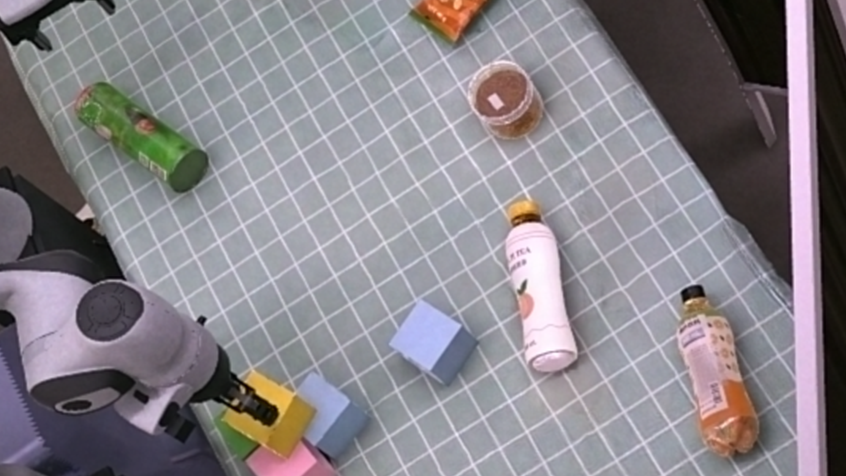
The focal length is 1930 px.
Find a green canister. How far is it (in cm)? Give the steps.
Pixel: (135, 141)
Endpoints: (87, 96), (201, 180)
Apparent size = √((201 - 87)² + (180 - 96)²) = 142 px
Physical size ≈ 20.2 cm
Distance from the camera = focal length · physical size / apparent size = 1930 · 20.2 / 142 = 274.5 cm
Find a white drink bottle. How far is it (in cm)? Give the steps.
Pixel: (522, 250)
Endpoints: (524, 213), (554, 369)
Apparent size = √((554 - 524)² + (369 - 213)²) = 159 px
Physical size ≈ 20.7 cm
Distance from the camera = focal length · physical size / apparent size = 1930 · 20.7 / 159 = 251.3 cm
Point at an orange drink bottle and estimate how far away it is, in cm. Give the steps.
Pixel: (713, 400)
Endpoints: (692, 383), (738, 369)
Apparent size = √((738 - 692)² + (383 - 369)²) = 48 px
Physical size ≈ 5.6 cm
Distance from the camera = focal length · physical size / apparent size = 1930 · 5.6 / 48 = 225.2 cm
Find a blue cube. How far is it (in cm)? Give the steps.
Pixel: (430, 328)
Endpoints: (404, 322), (464, 363)
Apparent size = √((464 - 404)² + (363 - 322)²) = 73 px
Physical size ≈ 9.4 cm
Distance from the camera = focal length · physical size / apparent size = 1930 · 9.4 / 73 = 248.5 cm
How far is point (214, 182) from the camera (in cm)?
265.3
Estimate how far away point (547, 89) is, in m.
2.561
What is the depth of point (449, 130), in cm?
257.7
